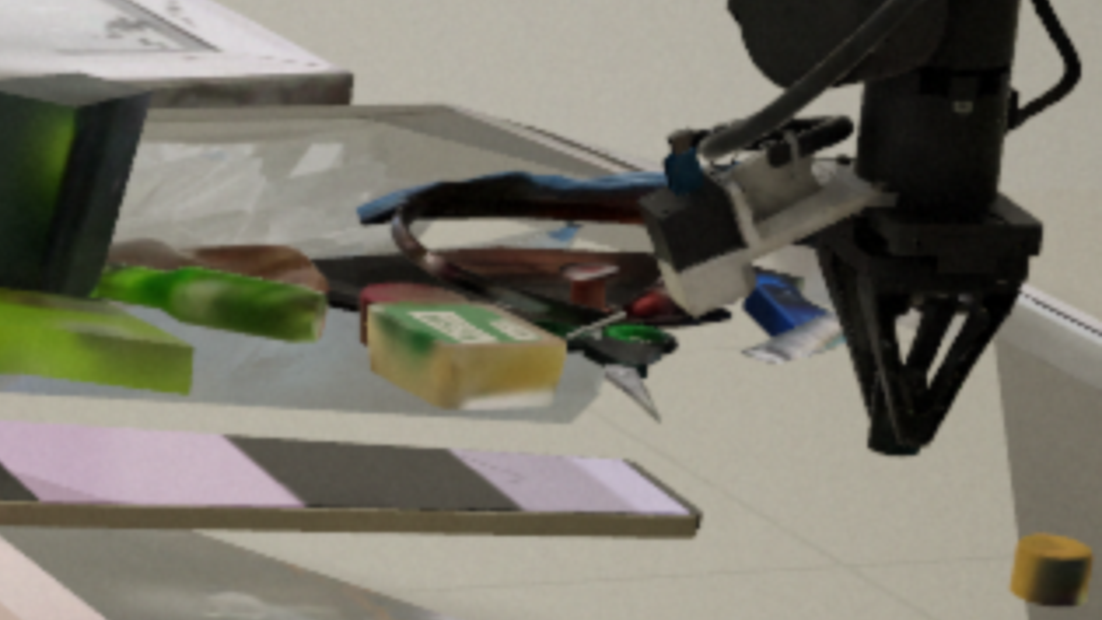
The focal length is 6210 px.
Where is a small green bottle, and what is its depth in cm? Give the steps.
Pixel: (278, 302)
Edge pixels: (101, 279), (324, 319)
Size in pixels = sqrt((324 - 101)^2 + (319 - 279)^2) = 227 px
Real size: about 9.6 cm
Distance = focal length * real size / size in pixels = 6210 * 9.6 / 227 = 262.6 cm
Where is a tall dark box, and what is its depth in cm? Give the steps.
Pixel: (8, 180)
Edge pixels: (1, 286), (59, 74)
Size in pixels = sqrt((59 - 1)^2 + (286 - 74)^2) = 220 px
Real size: about 9.0 cm
Distance = focal length * real size / size in pixels = 6210 * 9.0 / 220 = 254.0 cm
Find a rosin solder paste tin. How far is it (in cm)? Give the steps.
Pixel: (530, 362)
Edge pixels: (367, 355), (566, 355)
Size in pixels = 566 - 367 = 199 px
Real size: about 8.4 cm
Distance = focal length * real size / size in pixels = 6210 * 8.4 / 199 = 262.1 cm
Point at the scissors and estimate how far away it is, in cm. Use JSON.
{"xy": [631, 341], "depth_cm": 257.3}
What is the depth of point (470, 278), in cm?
257.4
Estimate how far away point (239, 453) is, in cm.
235.3
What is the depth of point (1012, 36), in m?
2.419
